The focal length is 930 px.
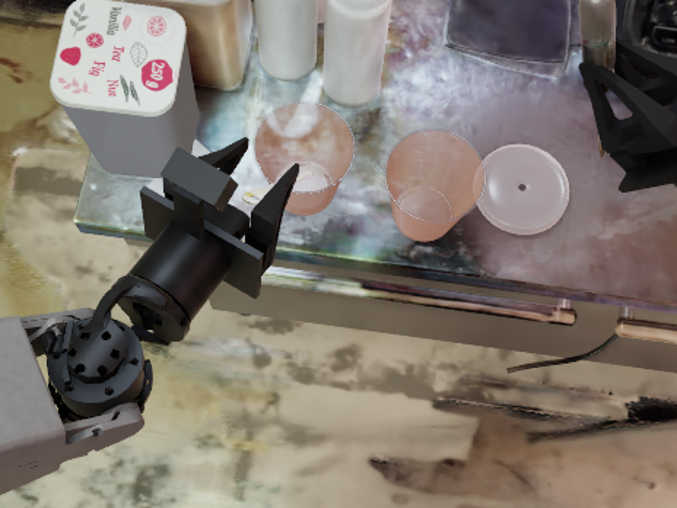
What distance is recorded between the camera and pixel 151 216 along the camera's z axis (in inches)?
27.52

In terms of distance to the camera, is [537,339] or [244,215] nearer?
[244,215]

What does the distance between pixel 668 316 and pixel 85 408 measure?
0.70 m

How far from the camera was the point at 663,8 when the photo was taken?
35.15 inches

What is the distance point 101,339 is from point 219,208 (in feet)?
0.38

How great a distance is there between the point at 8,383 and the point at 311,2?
46.1 cm

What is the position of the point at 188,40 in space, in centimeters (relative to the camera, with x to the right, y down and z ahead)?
(-14.2, -20.4, 88.8)

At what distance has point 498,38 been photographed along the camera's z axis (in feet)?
3.27

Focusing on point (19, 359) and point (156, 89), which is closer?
point (19, 359)

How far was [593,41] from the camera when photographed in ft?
2.13

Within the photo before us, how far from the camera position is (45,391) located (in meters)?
0.58

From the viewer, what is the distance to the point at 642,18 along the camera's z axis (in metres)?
0.90

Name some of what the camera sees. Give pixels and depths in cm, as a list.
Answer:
- translucent orange cup (428,171): 92.3 cm
- white bottle (288,60): 93.8 cm
- white lid (537,172): 94.7 cm
- screwdriver (597,48): 65.6 cm

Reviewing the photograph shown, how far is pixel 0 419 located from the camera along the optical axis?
559 mm

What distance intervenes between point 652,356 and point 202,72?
3.726 feet

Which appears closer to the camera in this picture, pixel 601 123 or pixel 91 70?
pixel 601 123

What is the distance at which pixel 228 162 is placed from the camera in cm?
74.2

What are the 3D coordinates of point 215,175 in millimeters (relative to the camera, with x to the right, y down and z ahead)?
(-80, -51, 606)
